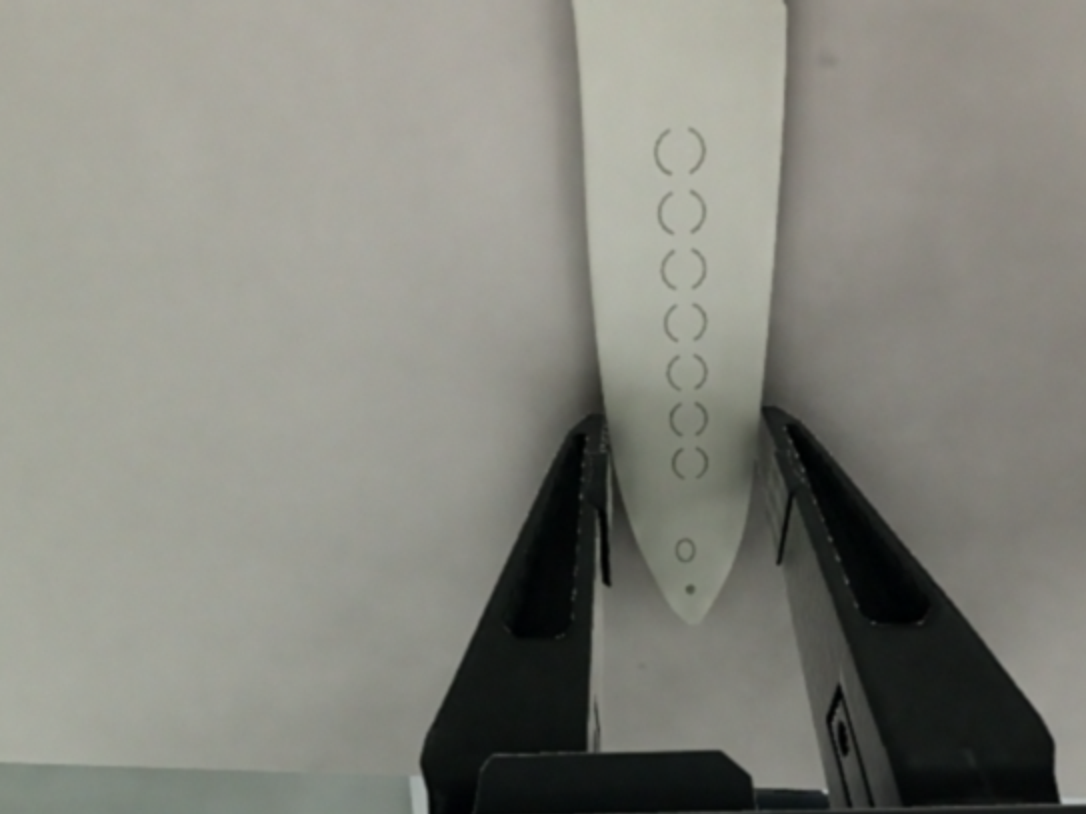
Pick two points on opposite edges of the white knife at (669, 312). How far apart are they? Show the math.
Real span ~ 2.9 cm
Edges: (594, 312), (770, 312)
Apparent span = 770 - 594 = 176 px
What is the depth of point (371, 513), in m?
0.13
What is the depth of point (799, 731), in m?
0.15
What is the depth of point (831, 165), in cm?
10.5
